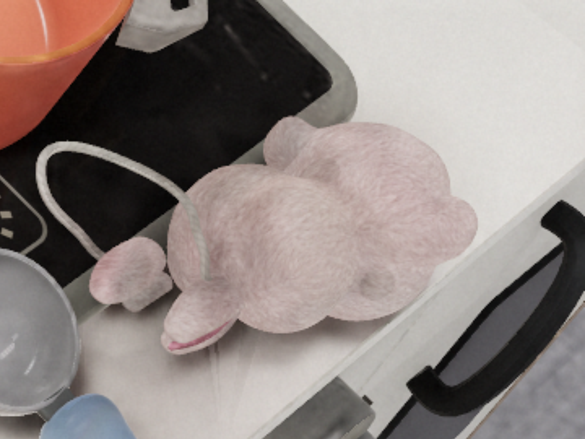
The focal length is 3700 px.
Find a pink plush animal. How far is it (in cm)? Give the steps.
Pixel: (372, 217)
Edge pixels: (87, 251), (474, 210)
Size in the image = sqrt((474 - 87)^2 + (251 - 210)^2) = 389 px
Real size ≈ 8.6 cm
Depth = focal length * real size / size in the image = 3700 * 8.6 / 389 = 81.8 cm
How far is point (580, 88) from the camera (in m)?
0.90
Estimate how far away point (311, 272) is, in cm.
79.2
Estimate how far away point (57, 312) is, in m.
0.77
